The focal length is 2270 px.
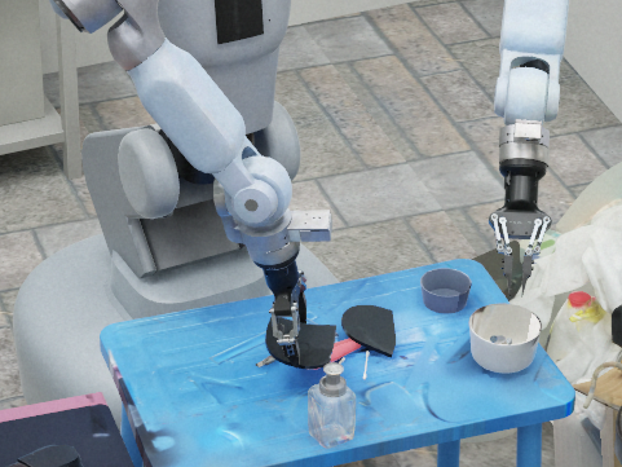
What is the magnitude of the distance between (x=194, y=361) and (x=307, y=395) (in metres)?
0.19

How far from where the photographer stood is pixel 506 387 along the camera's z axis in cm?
336.2

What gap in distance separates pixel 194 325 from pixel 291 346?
0.28m

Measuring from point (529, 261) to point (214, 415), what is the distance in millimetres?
515

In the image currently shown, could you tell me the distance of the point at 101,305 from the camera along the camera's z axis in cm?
387.2

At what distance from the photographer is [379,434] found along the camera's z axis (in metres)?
3.26

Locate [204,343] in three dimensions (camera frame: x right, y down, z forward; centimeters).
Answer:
(-16.1, 16.7, 344.6)

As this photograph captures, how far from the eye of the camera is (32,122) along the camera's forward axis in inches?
185.61

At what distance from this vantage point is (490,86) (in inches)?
200.75

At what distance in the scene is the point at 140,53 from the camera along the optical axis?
9.964 ft

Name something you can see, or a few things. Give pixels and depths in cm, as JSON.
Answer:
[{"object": "clear dispenser bottle", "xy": [340, 413], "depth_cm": 320.4}, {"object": "white container", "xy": [489, 356], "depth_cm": 336.1}, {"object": "small dark grey container", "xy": [441, 287], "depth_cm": 357.3}]

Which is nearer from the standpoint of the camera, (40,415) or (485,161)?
(40,415)

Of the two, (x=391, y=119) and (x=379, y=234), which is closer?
(x=379, y=234)

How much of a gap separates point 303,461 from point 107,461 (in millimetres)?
285

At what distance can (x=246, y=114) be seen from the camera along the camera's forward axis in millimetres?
3531

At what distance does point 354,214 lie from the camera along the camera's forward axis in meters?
4.64

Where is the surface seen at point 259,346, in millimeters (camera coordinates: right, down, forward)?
(-78, 171, 3442)
